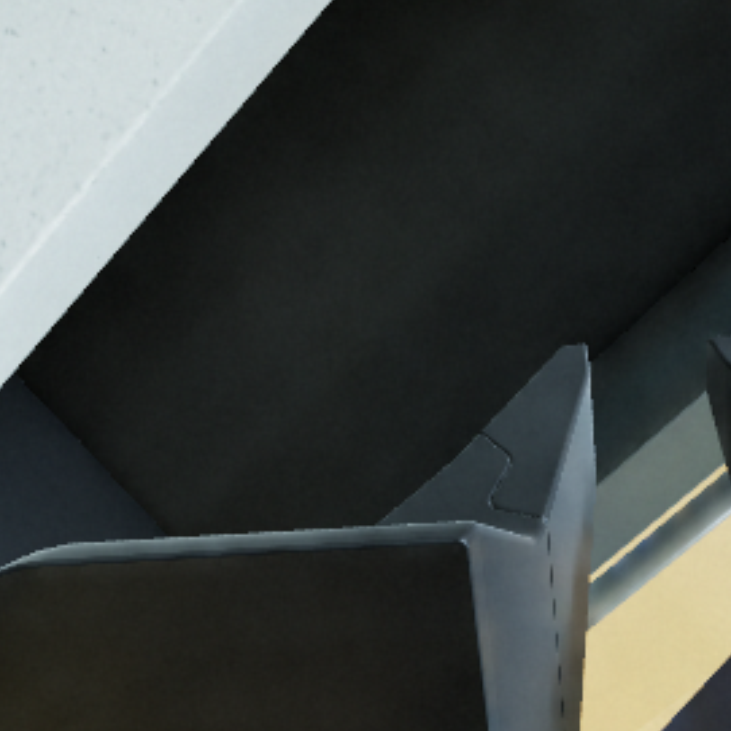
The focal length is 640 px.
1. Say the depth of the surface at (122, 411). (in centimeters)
50 cm
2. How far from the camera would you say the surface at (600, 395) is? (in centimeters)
30 cm
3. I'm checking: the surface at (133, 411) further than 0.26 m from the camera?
yes
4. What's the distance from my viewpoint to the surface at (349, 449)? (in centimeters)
44 cm
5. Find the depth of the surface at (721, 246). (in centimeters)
29 cm
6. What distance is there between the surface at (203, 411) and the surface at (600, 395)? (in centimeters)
26 cm
